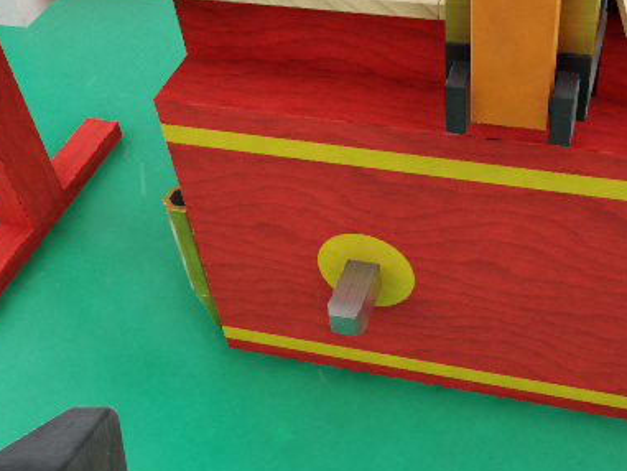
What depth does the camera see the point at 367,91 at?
Somewhere near 24 cm.
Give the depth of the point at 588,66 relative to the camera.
Approximately 18 cm.
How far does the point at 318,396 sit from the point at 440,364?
approx 4 cm
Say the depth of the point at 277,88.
It's roughly 25 cm from the lens.
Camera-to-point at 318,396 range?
That's 30 cm.
